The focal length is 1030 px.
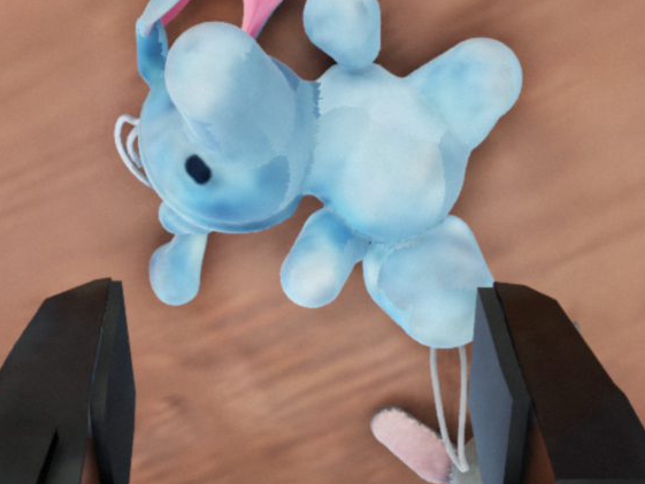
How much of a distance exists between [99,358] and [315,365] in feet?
0.37

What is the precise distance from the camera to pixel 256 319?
9.54 inches

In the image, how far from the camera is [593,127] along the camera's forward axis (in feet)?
0.71

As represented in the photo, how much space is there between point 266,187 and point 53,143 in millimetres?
59

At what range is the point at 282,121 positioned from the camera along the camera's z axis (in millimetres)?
177

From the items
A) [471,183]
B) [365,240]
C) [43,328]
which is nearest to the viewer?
[43,328]

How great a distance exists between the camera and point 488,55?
0.19 m

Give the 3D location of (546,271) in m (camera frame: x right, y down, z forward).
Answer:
(0.051, 0.007, 0.233)

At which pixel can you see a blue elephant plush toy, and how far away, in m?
(427, 271), 0.196 m

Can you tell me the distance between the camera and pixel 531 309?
0.14 meters

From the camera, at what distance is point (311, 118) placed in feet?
0.63

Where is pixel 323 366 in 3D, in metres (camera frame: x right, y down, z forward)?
(0.000, 0.030, 0.248)

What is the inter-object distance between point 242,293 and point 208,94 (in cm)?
8.8

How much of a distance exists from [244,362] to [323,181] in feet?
0.23

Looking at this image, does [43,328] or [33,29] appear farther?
[33,29]

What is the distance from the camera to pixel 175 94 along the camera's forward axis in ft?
0.53

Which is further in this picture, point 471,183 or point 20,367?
point 471,183

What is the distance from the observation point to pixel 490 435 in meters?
0.14
